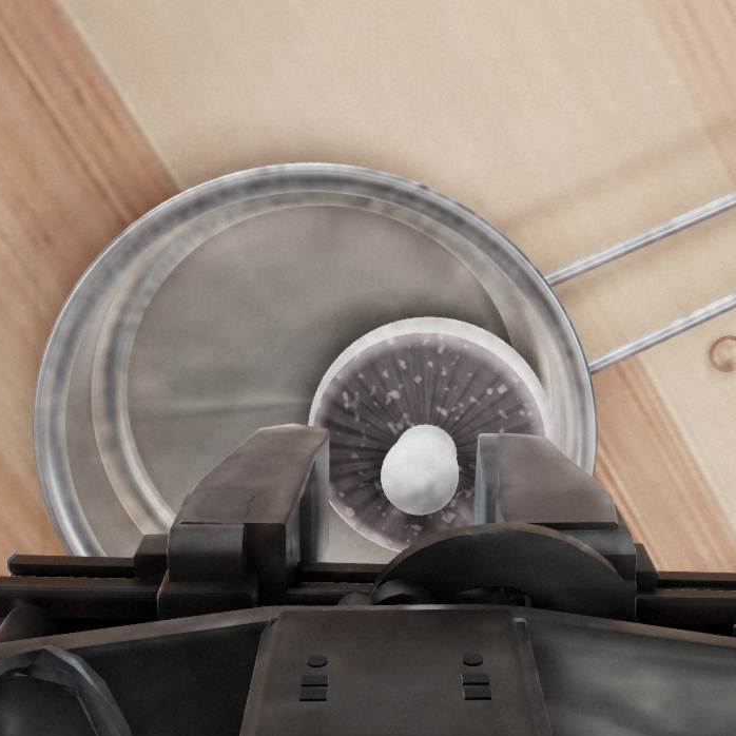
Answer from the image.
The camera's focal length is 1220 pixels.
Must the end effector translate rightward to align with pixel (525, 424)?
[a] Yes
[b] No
[a]
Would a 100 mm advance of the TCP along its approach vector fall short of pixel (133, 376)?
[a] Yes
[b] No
[b]
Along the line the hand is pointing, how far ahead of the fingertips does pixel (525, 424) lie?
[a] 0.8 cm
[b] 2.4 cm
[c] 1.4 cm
[b]
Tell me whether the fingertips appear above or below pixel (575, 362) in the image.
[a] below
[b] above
[a]
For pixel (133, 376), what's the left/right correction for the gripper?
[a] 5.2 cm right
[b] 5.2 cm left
[b]
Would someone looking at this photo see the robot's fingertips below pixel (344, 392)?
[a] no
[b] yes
[b]
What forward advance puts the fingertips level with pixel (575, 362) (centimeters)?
2.0 cm
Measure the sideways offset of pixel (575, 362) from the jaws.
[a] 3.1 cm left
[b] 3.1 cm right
[b]
